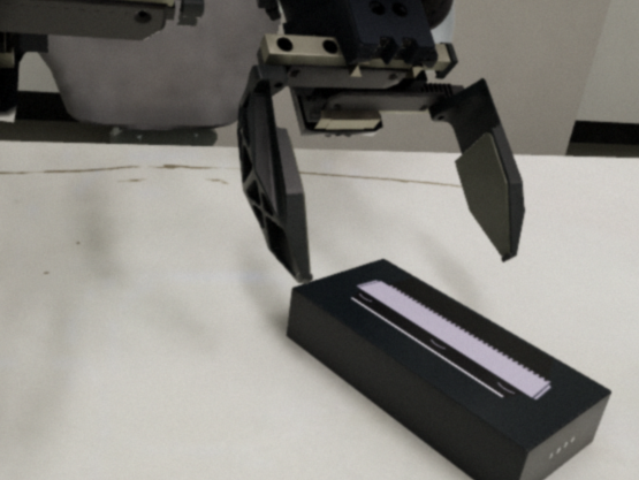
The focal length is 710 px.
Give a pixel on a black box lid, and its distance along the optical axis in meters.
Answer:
[510,411], 0.224 meters

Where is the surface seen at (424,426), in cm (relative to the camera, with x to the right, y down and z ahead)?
(3.6, 6.3, 23.8)

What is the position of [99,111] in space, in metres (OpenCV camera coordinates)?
(-0.162, -0.095, 0.527)

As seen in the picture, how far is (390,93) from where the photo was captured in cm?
29.7

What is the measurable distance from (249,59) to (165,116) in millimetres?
77

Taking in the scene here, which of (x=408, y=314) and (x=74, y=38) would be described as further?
(x=74, y=38)

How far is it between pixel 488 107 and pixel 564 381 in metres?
0.12

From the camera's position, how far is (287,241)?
9.84 inches

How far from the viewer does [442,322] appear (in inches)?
10.57

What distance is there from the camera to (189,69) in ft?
1.72

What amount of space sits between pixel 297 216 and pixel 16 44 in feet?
0.33

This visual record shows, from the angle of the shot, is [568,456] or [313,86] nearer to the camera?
[568,456]

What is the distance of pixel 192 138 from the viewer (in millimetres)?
579

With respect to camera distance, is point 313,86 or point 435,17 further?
point 435,17

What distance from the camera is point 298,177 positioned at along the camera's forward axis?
0.799 feet

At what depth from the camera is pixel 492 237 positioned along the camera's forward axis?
11.40 inches

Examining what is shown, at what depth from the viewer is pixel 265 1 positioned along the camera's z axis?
11.74 inches

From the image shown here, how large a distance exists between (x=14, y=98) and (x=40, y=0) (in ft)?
0.12
